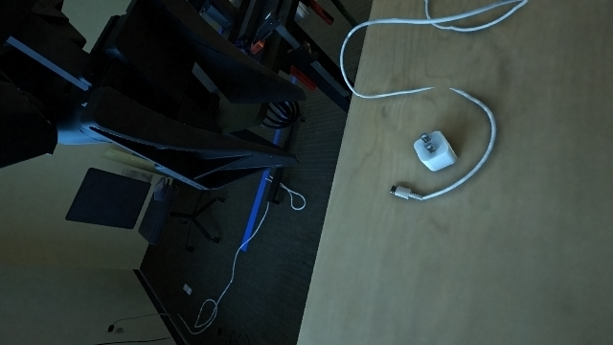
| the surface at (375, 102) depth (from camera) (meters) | 0.3 |
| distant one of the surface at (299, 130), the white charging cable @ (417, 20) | surface at (299, 130) |
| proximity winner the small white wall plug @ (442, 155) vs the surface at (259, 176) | small white wall plug @ (442, 155) |
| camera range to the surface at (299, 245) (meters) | 1.4 |
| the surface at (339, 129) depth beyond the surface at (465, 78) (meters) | 1.2 |
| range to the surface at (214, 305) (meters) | 1.7 |
